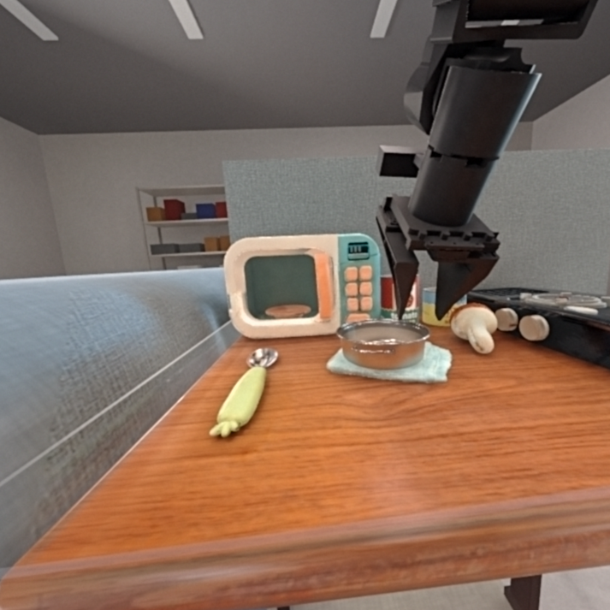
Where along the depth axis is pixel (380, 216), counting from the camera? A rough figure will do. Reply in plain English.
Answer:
Relative to the camera, pixel (380, 216) sits at a depth of 27 centimetres.
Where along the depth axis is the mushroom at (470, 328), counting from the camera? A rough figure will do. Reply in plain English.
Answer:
Relative to the camera, the mushroom at (470, 328) sits at a depth of 30 centimetres.
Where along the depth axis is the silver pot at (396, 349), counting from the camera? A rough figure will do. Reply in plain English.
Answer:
Relative to the camera, the silver pot at (396, 349) sits at a depth of 23 centimetres.
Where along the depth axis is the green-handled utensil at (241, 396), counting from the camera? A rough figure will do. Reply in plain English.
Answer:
Relative to the camera, the green-handled utensil at (241, 396) sits at a depth of 20 centimetres.
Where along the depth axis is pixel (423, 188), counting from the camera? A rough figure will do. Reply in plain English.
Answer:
Relative to the camera, pixel (423, 188) sits at a depth of 21 centimetres.
